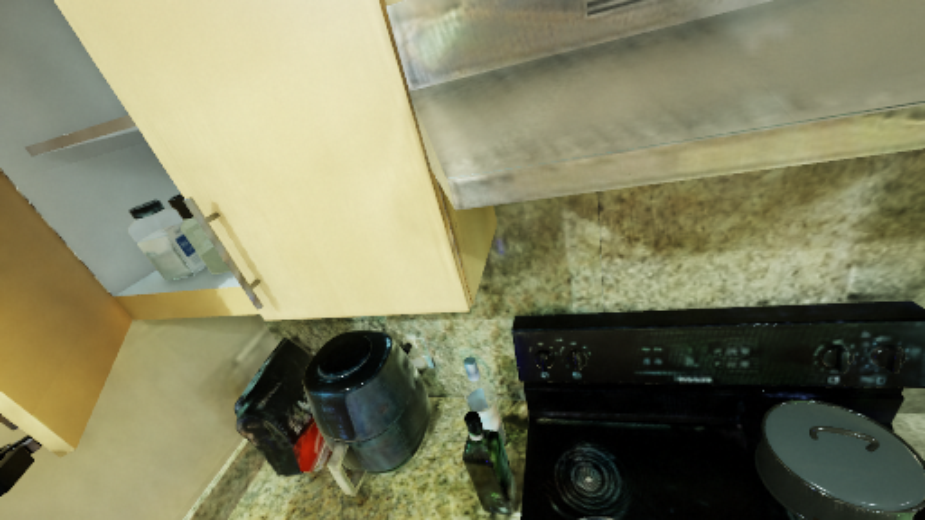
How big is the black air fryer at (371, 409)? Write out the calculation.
Physical span ≈ 38.8 cm
Edge pixels: (348, 332), (390, 472)
Span in the image = √((390 - 348)² + (472 - 332)²) = 146 px
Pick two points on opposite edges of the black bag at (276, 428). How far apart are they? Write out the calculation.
Physical span ≈ 35.7 cm
Edge pixels: (270, 354), (280, 474)
Span in the image = √((280 - 270)² + (474 - 354)²) = 120 px
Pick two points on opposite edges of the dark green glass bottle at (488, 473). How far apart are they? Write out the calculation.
Physical span ≈ 9.7 cm
Edge pixels: (470, 479), (511, 467)
Span in the image = √((511 - 470)² + (479 - 467)²) = 43 px
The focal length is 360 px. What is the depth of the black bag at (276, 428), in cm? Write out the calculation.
Distance = focal length × physical span / span in the image = 360 × 35.7 / 120 = 107.1 cm
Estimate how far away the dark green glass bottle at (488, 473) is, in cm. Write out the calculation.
Distance = focal length × physical span / span in the image = 360 × 9.7 / 43 = 81.2 cm
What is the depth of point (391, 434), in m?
0.922
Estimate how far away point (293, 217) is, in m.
0.537
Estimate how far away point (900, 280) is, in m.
0.684
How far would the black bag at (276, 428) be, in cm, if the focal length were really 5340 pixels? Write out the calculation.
Distance = focal length × physical span / span in the image = 5340 × 35.7 / 120 = 1588.7 cm
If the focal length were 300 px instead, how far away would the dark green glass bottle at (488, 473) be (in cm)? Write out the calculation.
Distance = focal length × physical span / span in the image = 300 × 9.7 / 43 = 67.7 cm
